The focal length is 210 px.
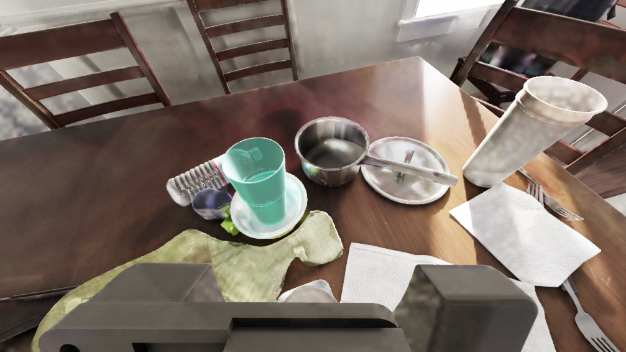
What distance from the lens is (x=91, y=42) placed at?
667mm

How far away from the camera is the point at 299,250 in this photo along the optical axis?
1.111ft

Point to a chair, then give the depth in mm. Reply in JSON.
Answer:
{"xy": [194, 9], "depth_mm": 852}

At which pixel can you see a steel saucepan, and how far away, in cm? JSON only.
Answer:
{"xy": [321, 153], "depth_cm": 51.0}

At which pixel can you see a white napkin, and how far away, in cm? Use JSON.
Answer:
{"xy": [527, 224], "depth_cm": 37.8}

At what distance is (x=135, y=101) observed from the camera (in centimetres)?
80.1

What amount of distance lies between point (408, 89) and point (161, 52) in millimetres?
1164

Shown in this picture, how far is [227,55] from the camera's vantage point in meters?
1.00

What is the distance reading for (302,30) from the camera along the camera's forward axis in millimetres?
1110

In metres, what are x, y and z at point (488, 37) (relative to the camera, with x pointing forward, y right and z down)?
(0.590, 0.499, -0.394)

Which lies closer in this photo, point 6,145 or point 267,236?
point 267,236

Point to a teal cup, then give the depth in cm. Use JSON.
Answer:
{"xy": [245, 169], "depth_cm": 34.5}

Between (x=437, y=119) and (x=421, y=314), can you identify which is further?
(x=437, y=119)

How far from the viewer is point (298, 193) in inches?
15.69

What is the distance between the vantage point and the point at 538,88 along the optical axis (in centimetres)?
33.6

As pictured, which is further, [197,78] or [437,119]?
[197,78]

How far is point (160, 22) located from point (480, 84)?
1.74 metres

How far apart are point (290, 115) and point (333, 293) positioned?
0.47m

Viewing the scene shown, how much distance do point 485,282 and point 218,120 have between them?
0.67m

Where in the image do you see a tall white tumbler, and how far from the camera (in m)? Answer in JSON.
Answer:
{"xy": [537, 122], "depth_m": 0.305}

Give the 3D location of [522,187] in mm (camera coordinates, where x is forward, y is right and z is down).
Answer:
(435, 438, 24)

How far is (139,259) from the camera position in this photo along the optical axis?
1.121ft
